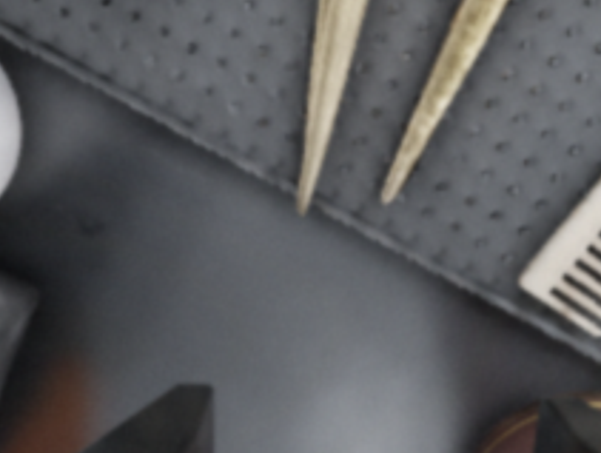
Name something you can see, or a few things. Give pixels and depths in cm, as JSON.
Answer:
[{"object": "gold scissors", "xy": [485, 7], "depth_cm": 22.7}]

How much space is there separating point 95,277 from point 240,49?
77 mm

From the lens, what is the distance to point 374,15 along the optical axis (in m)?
0.237

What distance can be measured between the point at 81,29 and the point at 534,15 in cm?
11.2

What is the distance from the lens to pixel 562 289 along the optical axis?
0.247 m

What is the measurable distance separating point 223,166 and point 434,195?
5.6 centimetres

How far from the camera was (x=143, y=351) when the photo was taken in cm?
27.4

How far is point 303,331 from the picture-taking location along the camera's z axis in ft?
0.881

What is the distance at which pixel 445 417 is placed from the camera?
273 millimetres

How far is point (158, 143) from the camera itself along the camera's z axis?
0.257m

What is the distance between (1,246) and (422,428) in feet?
0.427

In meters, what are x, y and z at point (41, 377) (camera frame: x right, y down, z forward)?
(-0.076, 0.044, 0.279)

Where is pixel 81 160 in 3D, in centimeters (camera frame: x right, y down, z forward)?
(-5.9, -1.8, 26.0)

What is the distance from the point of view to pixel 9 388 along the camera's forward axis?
0.921 feet

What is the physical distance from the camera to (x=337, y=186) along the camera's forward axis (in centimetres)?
25.0
